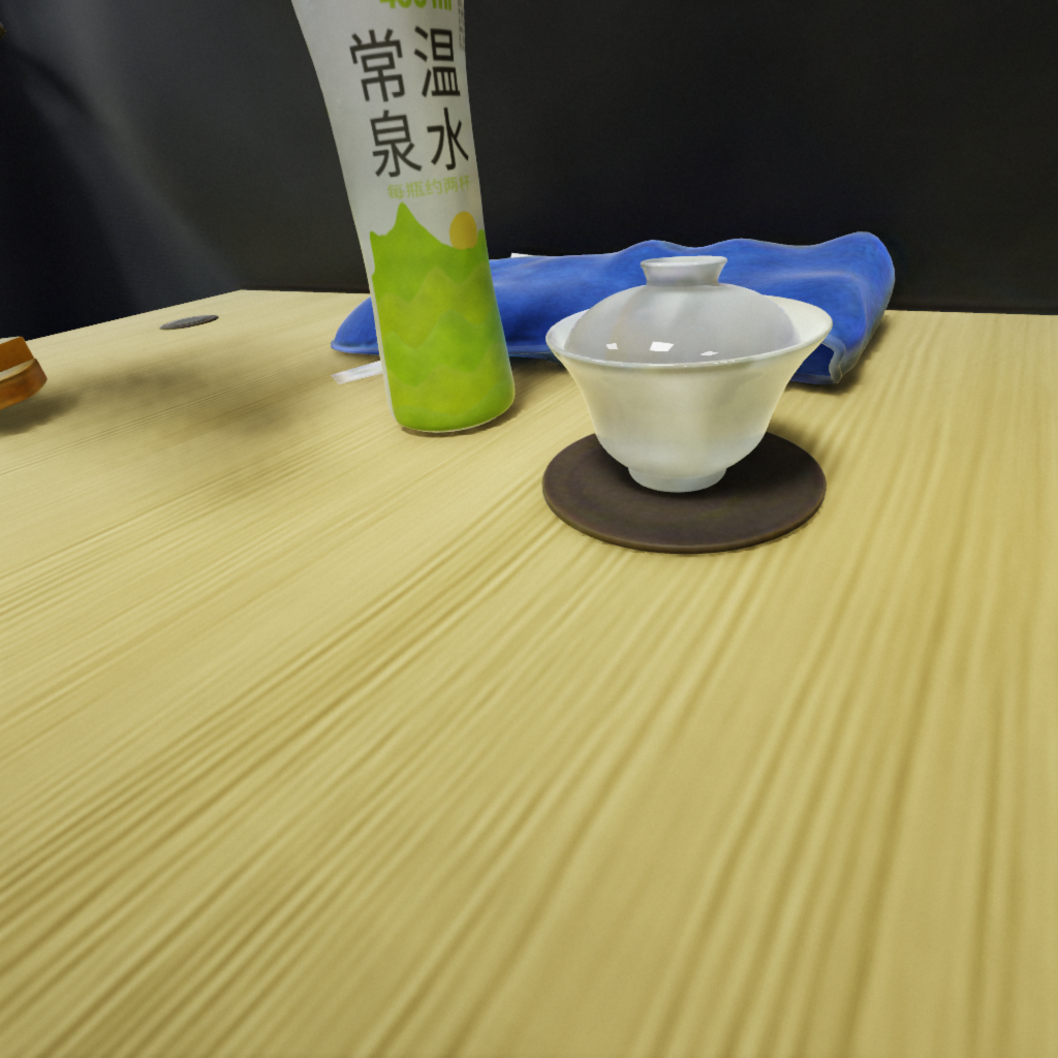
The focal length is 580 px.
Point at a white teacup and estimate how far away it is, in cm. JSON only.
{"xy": [659, 421], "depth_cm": 17.3}
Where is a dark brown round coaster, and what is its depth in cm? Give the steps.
Location: (777, 483)
Edge pixels: (542, 494), (825, 491)
Size in pixels = sqrt((825 - 542)^2 + (494 - 491)^2) = 283 px
True size ≈ 9.5 cm
Depth = focal length * true size / size in pixels = 580 * 9.5 / 283 = 19.5 cm
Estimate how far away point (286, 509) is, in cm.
23.1
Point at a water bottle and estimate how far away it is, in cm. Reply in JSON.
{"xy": [401, 117], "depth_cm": 21.2}
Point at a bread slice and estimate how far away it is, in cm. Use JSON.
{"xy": [21, 382], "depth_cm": 35.5}
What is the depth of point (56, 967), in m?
0.098
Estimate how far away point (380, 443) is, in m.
0.279
